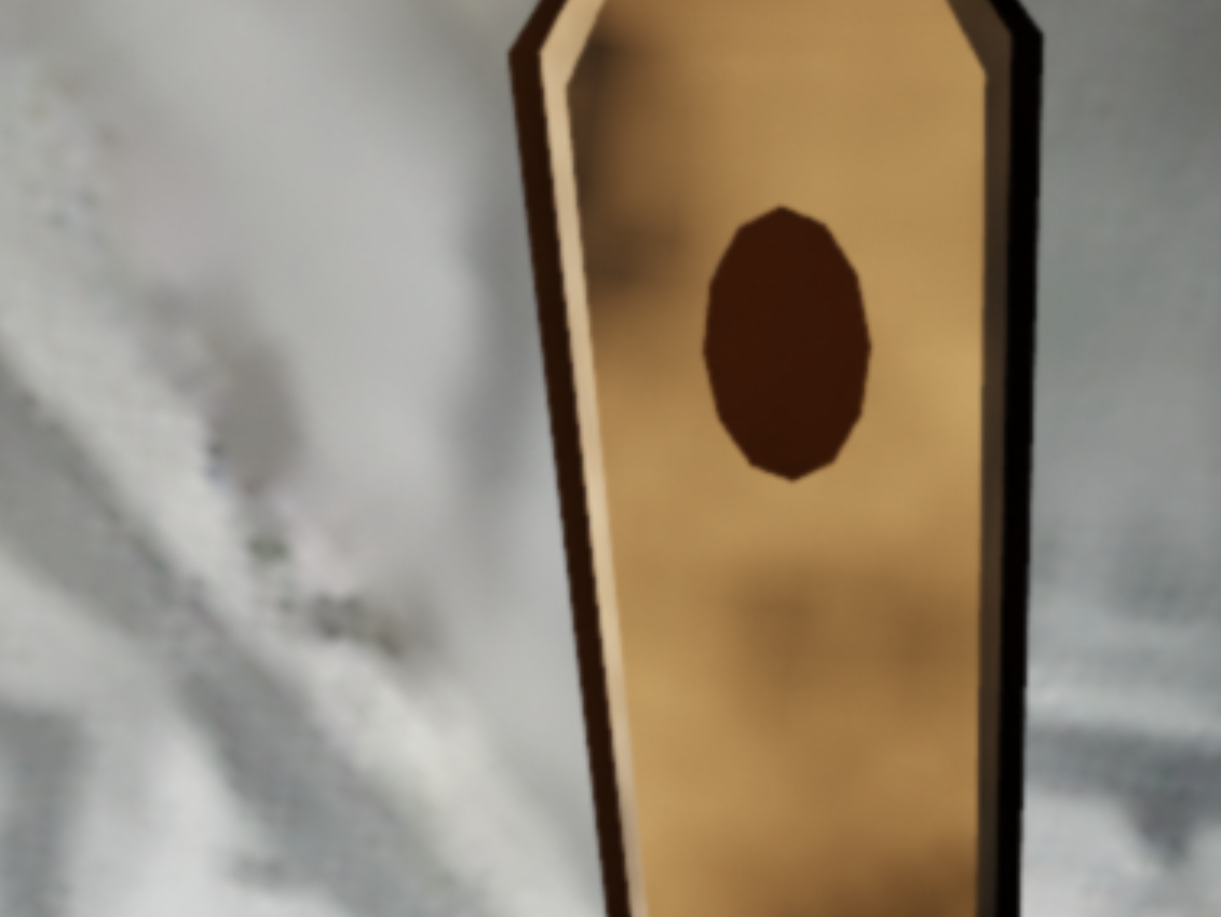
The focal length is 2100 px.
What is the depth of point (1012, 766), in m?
0.101
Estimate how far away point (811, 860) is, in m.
0.097
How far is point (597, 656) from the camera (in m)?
0.098
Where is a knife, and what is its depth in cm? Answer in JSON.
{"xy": [827, 199], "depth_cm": 8.2}
